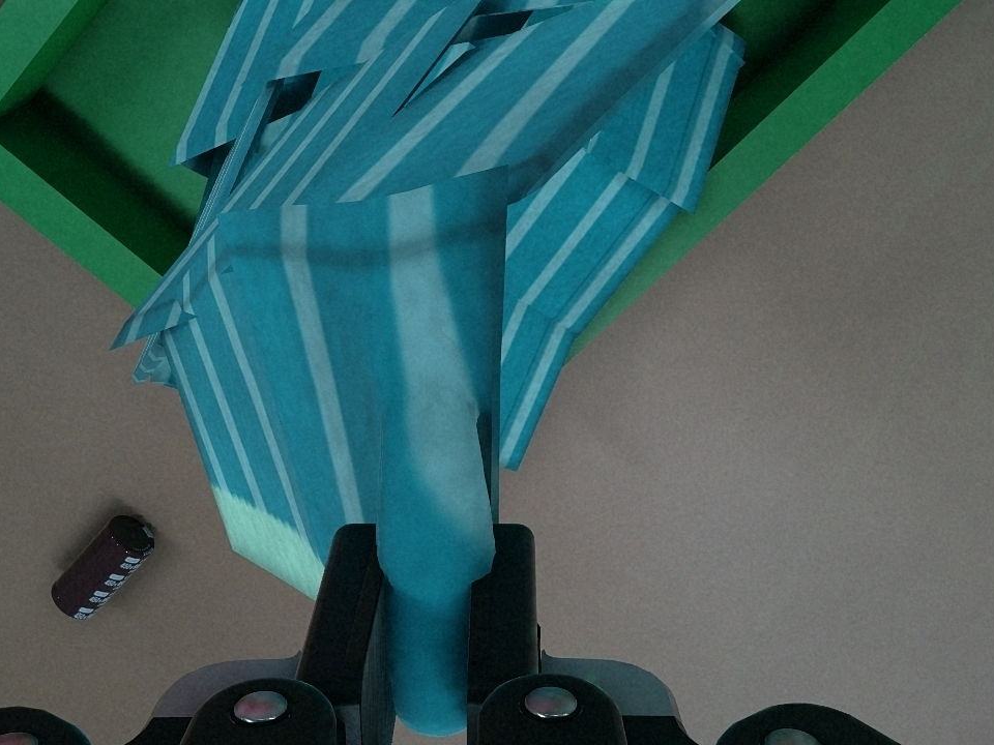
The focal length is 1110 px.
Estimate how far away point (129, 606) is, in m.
0.677
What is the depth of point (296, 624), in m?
0.683
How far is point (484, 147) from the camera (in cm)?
15.9
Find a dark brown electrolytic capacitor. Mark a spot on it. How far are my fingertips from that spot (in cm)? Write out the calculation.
Where the fingertips would meet: at (436, 602), depth ≈ 13.7 cm
Dark brown electrolytic capacitor: at (117, 544), depth ≈ 62.4 cm
Ahead = object depth - fingertip depth = 62.4 - 13.7 = 48.7 cm
Right of the fingertips ≈ -20.4 cm
Down from the fingertips ≈ 6.8 cm
Straight-line distance = √(ahead² + right² + down²) = √(48.7² + (-20.4)² + 6.8²) = 53.2 cm
